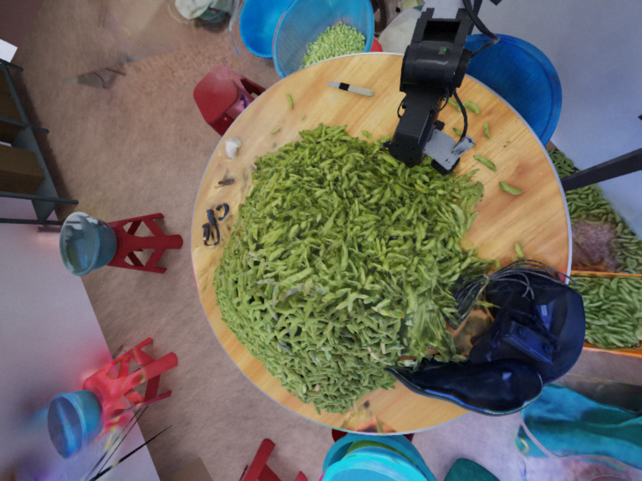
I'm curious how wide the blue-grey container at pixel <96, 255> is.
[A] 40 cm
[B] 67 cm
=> [A]
